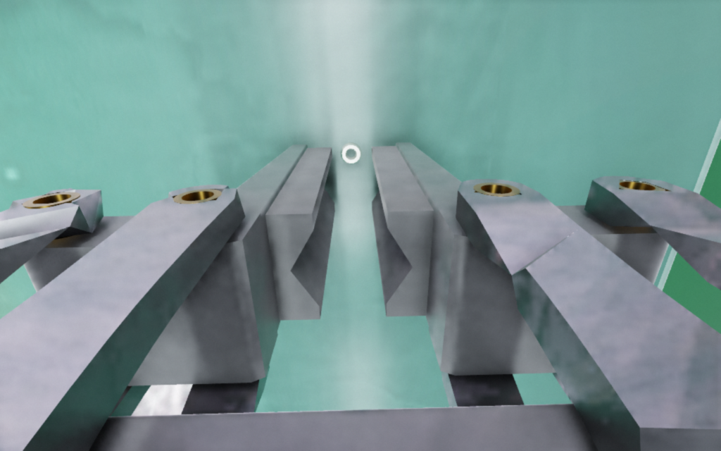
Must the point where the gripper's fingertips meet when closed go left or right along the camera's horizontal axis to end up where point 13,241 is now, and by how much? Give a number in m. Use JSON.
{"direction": "left", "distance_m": 0.034}

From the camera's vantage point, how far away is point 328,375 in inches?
5.93

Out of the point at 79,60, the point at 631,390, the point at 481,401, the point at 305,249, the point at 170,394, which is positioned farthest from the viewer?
the point at 170,394

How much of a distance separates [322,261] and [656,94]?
0.372ft

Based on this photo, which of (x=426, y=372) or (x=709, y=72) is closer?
(x=709, y=72)

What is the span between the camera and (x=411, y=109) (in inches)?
4.18

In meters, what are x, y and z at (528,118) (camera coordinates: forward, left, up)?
(0.108, -0.052, 0.033)

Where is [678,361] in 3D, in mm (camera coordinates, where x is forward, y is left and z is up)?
(19, -17, -7)

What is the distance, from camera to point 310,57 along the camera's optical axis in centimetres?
10.0

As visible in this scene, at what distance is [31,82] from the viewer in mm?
101

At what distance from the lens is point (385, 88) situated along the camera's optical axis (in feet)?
0.340

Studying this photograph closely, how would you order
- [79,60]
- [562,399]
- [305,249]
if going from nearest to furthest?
[305,249], [79,60], [562,399]

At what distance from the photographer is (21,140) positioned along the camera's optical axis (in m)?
0.108

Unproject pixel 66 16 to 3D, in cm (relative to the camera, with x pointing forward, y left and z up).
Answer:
(9.5, 8.0, 5.7)

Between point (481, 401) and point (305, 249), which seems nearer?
point (481, 401)

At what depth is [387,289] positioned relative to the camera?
6.6 centimetres

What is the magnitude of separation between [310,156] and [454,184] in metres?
0.044

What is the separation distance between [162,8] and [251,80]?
28 millimetres

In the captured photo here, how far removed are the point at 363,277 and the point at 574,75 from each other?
9.4 cm

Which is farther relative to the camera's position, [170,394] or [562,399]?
[562,399]

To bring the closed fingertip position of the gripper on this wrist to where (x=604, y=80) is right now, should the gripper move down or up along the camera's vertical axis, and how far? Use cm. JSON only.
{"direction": "up", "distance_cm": 3.0}

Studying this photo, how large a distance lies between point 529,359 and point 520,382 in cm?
12.3

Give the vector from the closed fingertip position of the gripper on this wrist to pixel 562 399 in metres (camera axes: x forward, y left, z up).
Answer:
(0.051, -0.096, -0.094)

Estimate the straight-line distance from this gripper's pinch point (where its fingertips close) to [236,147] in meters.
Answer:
0.038

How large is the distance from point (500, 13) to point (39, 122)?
0.458 feet

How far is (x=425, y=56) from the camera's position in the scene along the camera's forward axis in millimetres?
100

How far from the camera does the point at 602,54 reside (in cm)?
10.1
